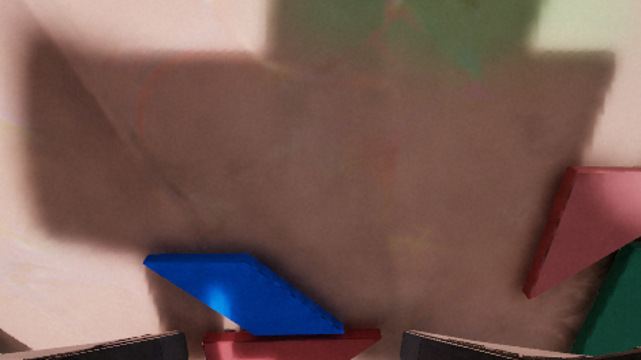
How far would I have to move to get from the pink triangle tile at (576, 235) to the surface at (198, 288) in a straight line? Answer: approx. 111 mm
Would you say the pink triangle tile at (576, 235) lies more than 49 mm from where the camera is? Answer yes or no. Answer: yes
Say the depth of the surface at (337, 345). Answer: approx. 108 mm
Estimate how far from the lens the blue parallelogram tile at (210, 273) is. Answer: approx. 93 mm
